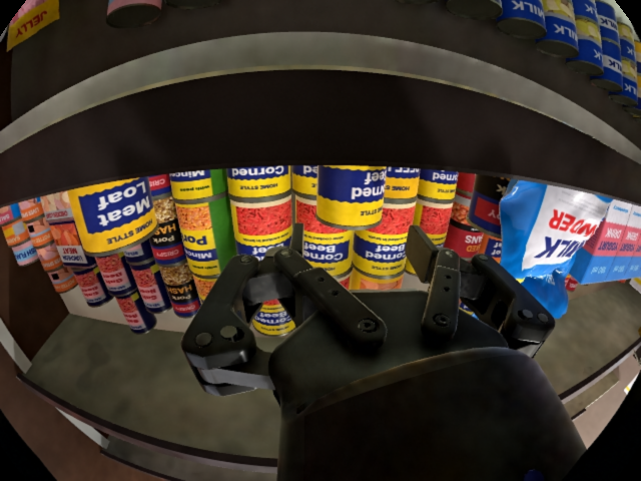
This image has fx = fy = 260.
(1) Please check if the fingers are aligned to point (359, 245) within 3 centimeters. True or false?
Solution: False
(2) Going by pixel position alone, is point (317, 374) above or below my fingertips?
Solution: In the image, point (317, 374) is below the fingertips.
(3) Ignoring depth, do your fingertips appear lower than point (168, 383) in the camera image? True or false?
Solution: False.
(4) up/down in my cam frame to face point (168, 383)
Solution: Camera frame says down.
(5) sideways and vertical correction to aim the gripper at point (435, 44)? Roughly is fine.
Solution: About 12 centimeters right and 18 centimeters up.
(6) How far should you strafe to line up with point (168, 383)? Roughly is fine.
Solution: 26 centimeters left, more or less.
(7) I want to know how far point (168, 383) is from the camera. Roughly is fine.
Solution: Depth: 32 centimeters.
